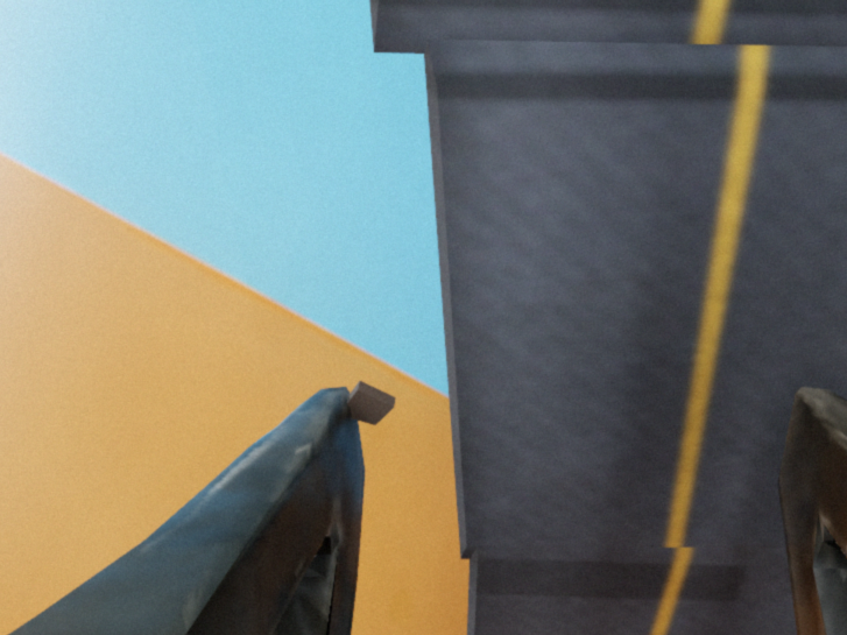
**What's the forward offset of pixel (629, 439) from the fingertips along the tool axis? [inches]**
0.5

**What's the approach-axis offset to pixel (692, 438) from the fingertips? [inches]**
0.5

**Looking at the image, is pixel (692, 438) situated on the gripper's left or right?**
right

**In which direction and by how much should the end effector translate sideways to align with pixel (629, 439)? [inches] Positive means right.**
0.3

